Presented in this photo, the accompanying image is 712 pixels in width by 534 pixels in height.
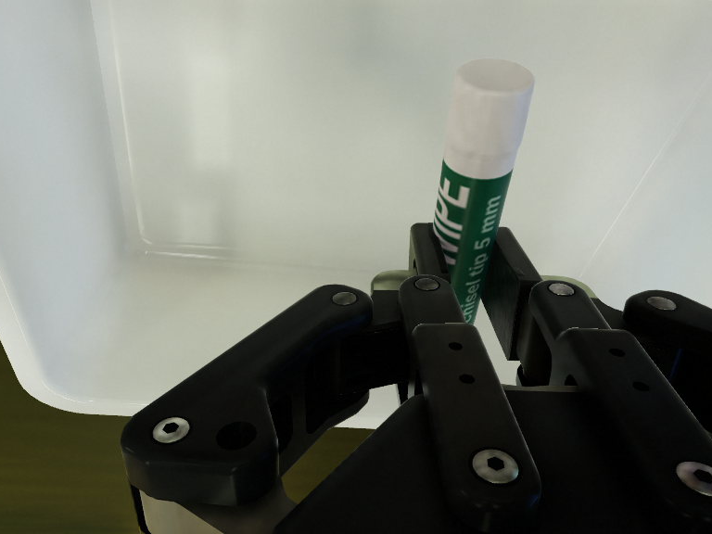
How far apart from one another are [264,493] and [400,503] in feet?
0.068

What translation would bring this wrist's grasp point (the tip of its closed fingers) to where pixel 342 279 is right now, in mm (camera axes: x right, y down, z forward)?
(-38, 11, 206)

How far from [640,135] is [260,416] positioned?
0.302 meters

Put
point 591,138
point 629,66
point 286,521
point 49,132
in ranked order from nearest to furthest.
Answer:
point 286,521, point 49,132, point 629,66, point 591,138

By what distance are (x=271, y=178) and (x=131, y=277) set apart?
0.109 meters

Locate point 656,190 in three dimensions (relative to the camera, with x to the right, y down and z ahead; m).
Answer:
(0.170, -0.043, 0.337)

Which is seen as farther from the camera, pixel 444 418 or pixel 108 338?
pixel 108 338

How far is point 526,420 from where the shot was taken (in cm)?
9.2

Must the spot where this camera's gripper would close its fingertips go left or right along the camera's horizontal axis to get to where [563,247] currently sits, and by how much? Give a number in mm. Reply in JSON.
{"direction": "right", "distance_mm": 104}

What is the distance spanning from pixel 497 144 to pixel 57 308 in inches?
9.52

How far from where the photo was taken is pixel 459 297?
0.166 meters

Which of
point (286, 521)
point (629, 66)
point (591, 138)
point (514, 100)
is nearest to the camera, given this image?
point (286, 521)

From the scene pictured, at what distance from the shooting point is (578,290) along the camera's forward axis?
0.419ft

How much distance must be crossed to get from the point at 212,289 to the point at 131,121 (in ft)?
0.364

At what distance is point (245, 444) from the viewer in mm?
88

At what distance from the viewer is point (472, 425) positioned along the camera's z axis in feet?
0.267

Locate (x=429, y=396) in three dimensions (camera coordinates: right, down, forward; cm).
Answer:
(1.1, 2.0, 9.0)

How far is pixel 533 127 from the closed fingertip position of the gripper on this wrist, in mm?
172

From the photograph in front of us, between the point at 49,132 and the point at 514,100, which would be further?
the point at 49,132

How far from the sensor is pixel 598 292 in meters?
0.388

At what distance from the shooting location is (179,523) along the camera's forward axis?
0.085 m

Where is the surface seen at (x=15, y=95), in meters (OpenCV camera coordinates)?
(-0.130, -0.065, 0.215)

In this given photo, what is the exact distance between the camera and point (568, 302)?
123 millimetres

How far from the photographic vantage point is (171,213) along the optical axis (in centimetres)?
34.3

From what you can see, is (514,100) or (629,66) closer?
(514,100)

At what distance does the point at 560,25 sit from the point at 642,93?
6.3 centimetres

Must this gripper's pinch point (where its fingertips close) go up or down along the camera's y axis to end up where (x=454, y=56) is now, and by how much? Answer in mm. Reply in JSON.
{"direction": "up", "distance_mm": 99}
